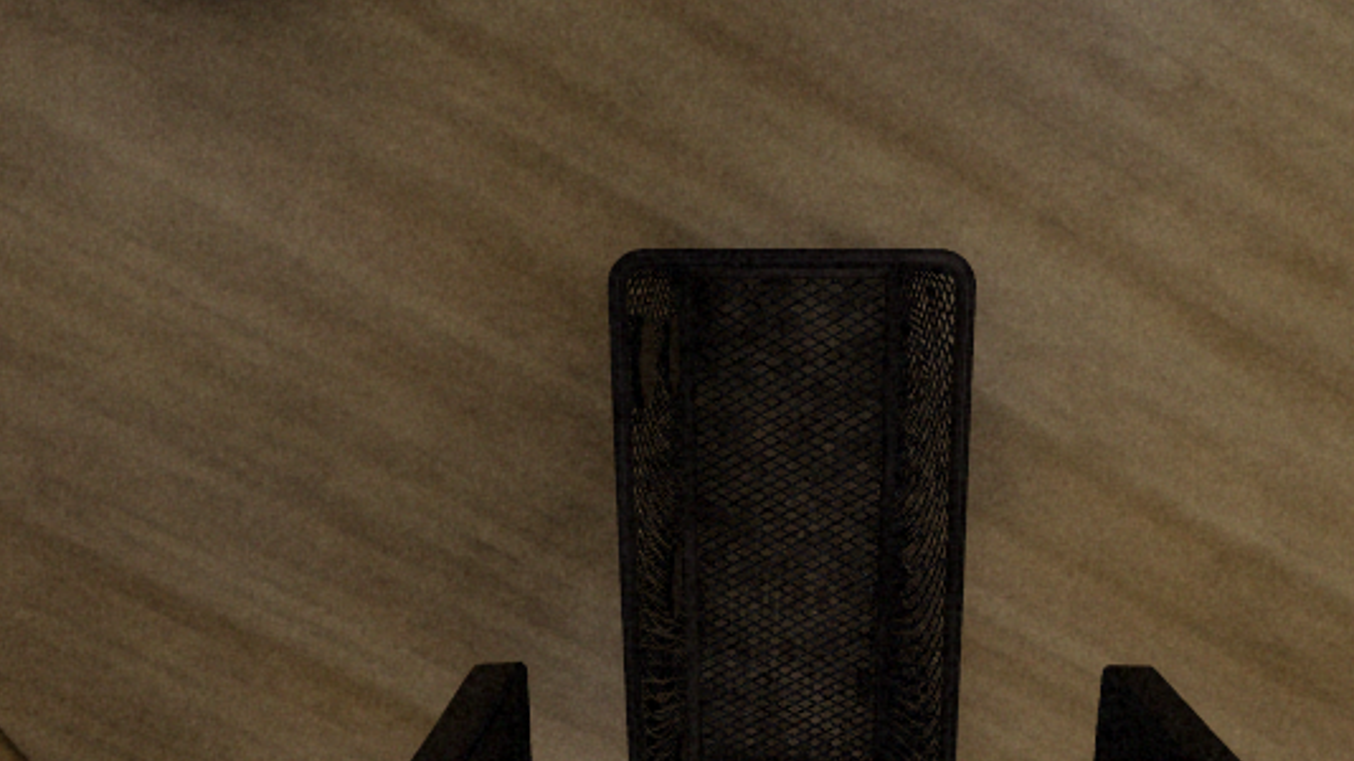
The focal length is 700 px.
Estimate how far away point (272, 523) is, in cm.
18.7
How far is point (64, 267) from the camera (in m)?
0.18
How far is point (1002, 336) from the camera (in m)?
0.18
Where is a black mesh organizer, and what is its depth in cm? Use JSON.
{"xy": [670, 688], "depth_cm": 16.2}
